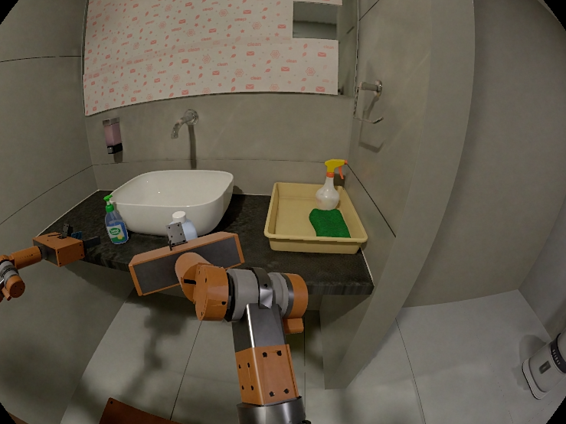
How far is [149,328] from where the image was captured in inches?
44.46

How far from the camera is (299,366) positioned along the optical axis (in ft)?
3.37

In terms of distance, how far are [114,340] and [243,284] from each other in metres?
1.47

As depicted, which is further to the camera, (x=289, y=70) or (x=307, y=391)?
(x=307, y=391)

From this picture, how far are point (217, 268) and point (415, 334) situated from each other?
1.51 m

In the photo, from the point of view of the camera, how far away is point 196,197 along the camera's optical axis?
36.22 inches

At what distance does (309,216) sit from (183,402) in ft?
3.49

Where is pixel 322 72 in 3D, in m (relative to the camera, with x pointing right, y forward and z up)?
(0.150, 0.757, 0.523)

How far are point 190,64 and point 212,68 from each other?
100 mm

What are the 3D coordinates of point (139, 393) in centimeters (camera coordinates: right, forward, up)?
(-71.6, 75.7, -91.1)

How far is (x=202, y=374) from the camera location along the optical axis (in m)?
0.94

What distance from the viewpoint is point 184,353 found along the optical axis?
3.375 feet

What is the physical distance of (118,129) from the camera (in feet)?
2.84

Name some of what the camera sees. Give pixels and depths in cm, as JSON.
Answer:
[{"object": "chrome wall tap", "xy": [189, 120], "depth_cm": 84.0}, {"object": "white spray bottle", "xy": [325, 200], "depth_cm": 87.3}, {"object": "chrome wall-mounted holder", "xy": [364, 86], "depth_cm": 54.4}, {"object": "wall soap dispenser", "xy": [111, 138], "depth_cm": 83.7}]

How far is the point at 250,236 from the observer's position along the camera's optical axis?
0.73 metres

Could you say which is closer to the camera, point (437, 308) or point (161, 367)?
point (161, 367)

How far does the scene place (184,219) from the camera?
1.683ft

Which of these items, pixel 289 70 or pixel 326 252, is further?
pixel 289 70
